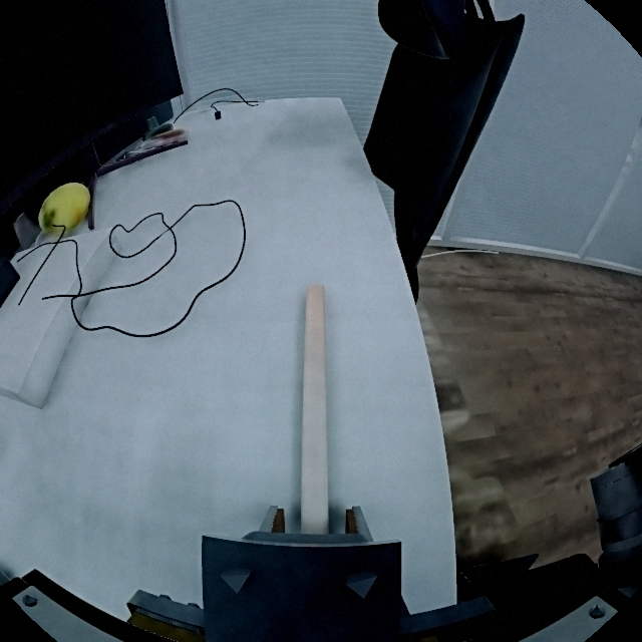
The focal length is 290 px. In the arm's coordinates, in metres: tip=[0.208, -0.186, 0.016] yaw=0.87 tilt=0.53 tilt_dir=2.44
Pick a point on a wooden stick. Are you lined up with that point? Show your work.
Wooden stick: pixel (313, 480)
Where the gripper would land: (315, 520)
Offset right in the image ≈ -0.001 m
Offset up in the image ≈ 0.020 m
Image right, in the arm's axes = (cos(yaw), sin(yaw)) = (cos(0.87), sin(0.87)) = (0.645, 0.764)
Image up, in the arm's axes = (-sin(yaw), cos(yaw)) = (-0.764, 0.645)
Move = offset right · image right + offset up · image up = -0.001 · (0.645, 0.764) + 0.020 · (-0.764, 0.645) = (-0.016, 0.012) m
Goal = tip + move = (0.208, -0.186) + (-0.016, 0.012) = (0.192, -0.174) m
Length of the move = √((-0.016)² + 0.012²) = 0.02000 m
Lined up (within 0.02 m)? 0.02000 ≥ 0.02, so no
